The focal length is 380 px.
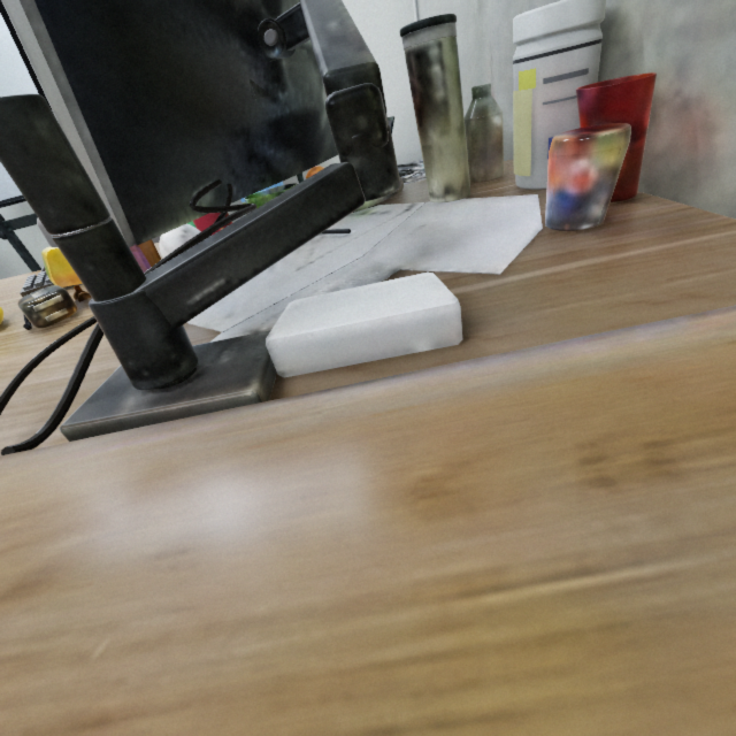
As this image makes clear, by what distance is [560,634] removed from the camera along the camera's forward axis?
0.345 ft

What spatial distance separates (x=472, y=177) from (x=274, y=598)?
0.753 m

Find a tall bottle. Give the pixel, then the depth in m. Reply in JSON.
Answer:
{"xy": [452, 174], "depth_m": 0.598}

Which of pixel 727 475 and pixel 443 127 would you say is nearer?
pixel 727 475

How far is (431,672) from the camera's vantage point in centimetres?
10.4

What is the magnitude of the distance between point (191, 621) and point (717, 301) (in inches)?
14.58

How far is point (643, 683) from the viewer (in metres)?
0.094

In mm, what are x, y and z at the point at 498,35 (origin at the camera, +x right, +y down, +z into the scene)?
(283, -723, 823)

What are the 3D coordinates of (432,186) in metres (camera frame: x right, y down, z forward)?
(0.106, -0.297, 0.622)

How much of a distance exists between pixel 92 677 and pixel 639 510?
0.609 feet

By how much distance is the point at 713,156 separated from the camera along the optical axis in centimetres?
39.4

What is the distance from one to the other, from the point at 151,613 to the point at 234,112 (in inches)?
22.81

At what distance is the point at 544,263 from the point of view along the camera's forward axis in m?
0.380

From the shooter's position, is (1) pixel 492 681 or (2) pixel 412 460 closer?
(1) pixel 492 681

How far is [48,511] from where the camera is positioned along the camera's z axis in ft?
0.601

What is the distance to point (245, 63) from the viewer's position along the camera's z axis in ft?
1.639

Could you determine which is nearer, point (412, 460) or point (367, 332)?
point (412, 460)

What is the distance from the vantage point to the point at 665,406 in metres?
0.160

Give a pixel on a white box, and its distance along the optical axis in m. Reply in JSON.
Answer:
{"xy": [365, 314], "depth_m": 0.289}
